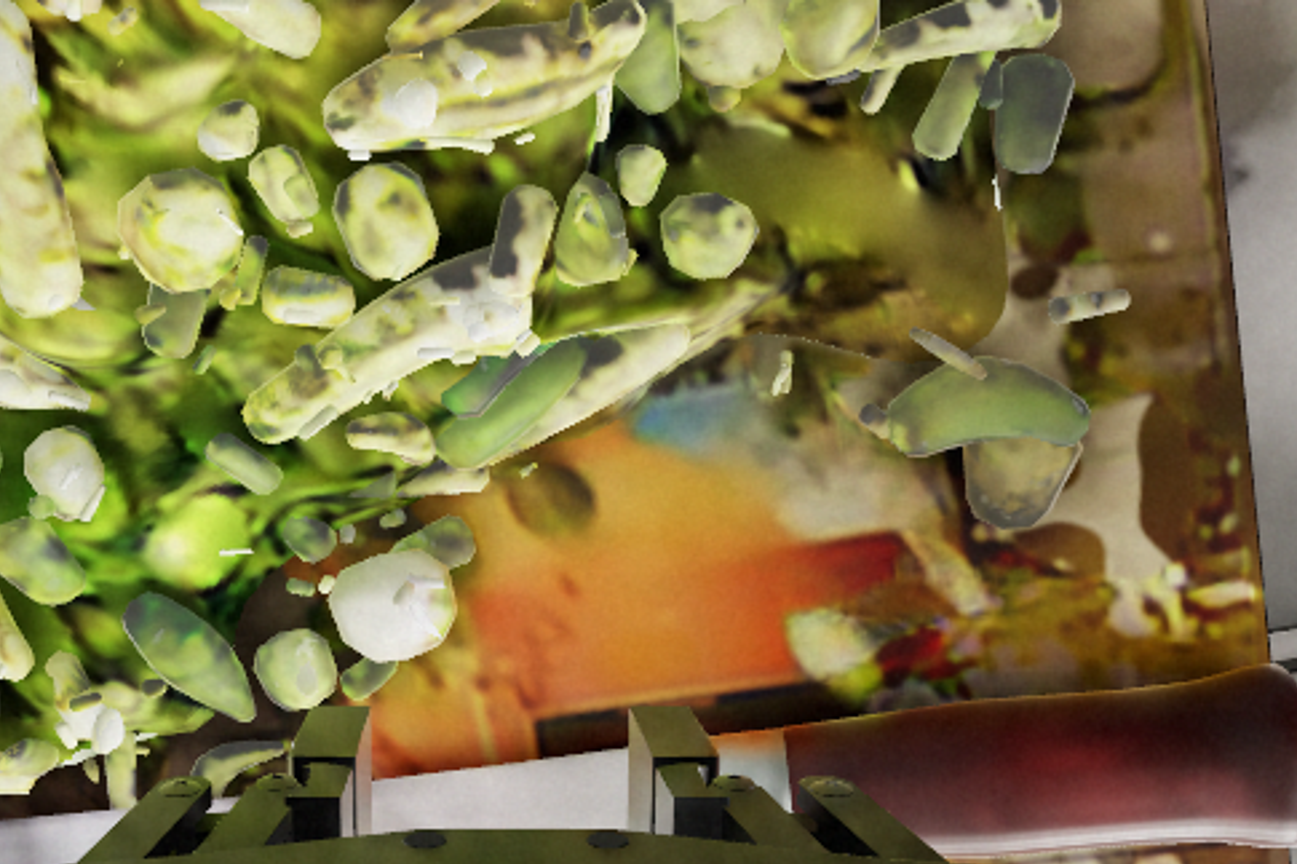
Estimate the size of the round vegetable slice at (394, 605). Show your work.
Real size ≈ 2.7 cm
Edge pixels: (339, 629), (451, 582)
Size in the image = √((451 − 339)² + (629 − 582)²) = 121 px
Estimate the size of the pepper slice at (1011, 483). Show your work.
Real size ≈ 2.0 cm
Edge pixels: (965, 487), (1066, 479)
Size in the image = √((1066 − 965)² + (487 − 479)²) = 101 px
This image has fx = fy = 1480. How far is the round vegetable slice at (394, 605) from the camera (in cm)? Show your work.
Depth = focal length × real size ÷ size in the image = 1480 × 2.7 ÷ 121 = 33.0 cm
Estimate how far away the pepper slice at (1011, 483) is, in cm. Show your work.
Depth = focal length × real size ÷ size in the image = 1480 × 2.0 ÷ 101 = 29.3 cm
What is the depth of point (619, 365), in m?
0.30
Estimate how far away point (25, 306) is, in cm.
28.6
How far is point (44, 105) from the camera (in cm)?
28.2
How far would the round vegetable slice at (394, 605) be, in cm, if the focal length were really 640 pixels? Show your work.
Depth = focal length × real size ÷ size in the image = 640 × 2.7 ÷ 121 = 14.3 cm
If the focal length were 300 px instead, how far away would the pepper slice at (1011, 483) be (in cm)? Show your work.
Depth = focal length × real size ÷ size in the image = 300 × 2.0 ÷ 101 = 5.9 cm
